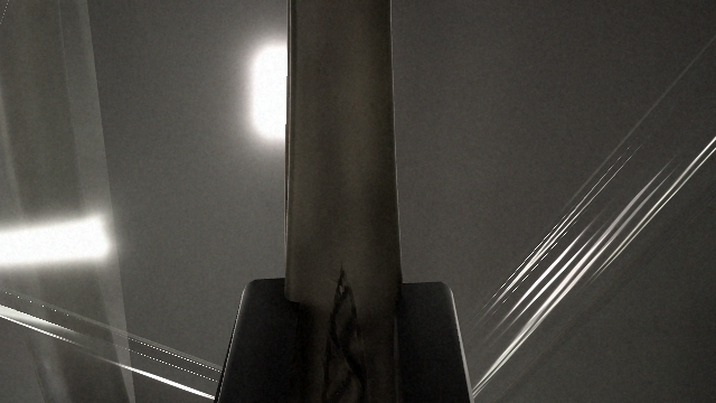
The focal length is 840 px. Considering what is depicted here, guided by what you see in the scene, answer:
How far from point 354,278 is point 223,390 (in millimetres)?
19

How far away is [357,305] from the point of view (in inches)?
3.57

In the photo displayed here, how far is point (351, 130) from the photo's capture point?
0.078 metres

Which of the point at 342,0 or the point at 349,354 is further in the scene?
the point at 349,354

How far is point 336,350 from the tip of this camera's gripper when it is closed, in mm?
7

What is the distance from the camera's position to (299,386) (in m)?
0.090

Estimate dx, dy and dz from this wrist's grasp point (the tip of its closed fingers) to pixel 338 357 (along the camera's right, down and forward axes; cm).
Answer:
(-0.1, -0.1, -0.6)

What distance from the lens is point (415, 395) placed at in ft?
0.255

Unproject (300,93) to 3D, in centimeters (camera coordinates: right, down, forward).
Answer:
(-0.5, -1.0, 7.6)

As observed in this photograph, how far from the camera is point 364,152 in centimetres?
8.0

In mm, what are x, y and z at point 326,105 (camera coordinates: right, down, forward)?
(-3, -9, 77)

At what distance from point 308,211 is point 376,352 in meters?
0.020

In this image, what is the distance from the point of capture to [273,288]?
93mm

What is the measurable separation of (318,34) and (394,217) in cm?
2.2

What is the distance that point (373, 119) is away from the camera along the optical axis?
0.078 m

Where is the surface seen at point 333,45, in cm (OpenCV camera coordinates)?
(-0.2, -1.4, 7.4)

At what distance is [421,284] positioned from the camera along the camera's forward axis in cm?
9.4

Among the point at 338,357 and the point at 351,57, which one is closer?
the point at 351,57

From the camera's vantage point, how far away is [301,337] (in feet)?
0.305

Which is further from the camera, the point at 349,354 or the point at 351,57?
the point at 349,354

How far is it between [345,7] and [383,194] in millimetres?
20
